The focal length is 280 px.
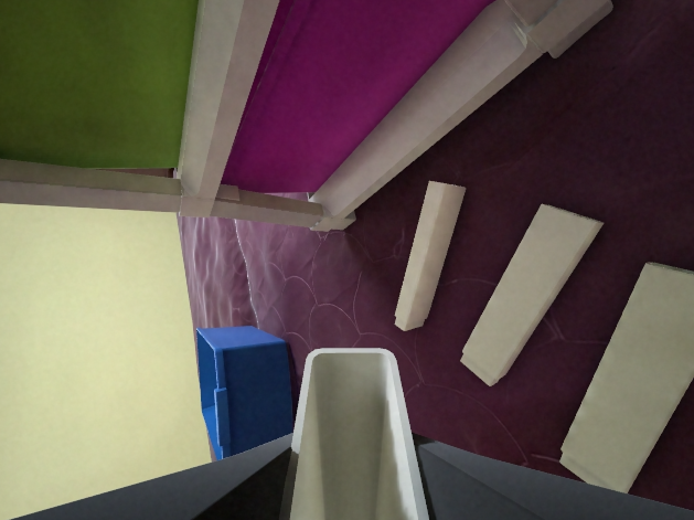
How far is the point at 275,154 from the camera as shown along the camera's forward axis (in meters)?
0.298

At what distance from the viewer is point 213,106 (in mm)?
197

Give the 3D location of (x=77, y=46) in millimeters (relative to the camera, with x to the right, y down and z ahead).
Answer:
(-165, -131, 174)

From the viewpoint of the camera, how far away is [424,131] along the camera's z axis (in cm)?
26.4

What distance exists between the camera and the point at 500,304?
0.808 feet

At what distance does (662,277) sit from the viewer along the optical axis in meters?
0.170

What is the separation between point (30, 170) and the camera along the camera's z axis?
0.223 meters

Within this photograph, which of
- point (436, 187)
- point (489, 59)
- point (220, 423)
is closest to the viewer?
point (489, 59)

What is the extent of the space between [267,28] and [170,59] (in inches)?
3.56

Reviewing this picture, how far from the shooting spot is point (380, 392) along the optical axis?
0.072 meters

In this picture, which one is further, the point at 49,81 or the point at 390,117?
the point at 390,117

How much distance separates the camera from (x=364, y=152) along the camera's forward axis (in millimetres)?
315

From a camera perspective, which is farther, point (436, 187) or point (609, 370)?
point (436, 187)

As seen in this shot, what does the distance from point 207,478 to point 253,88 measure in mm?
497

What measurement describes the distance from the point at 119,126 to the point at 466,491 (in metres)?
0.314

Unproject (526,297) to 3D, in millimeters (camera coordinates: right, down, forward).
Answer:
(145, 30, 229)

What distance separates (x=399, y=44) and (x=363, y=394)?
251 mm

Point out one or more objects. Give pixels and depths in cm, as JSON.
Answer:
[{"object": "white plastic leg", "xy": [447, 212], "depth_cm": 28.0}]
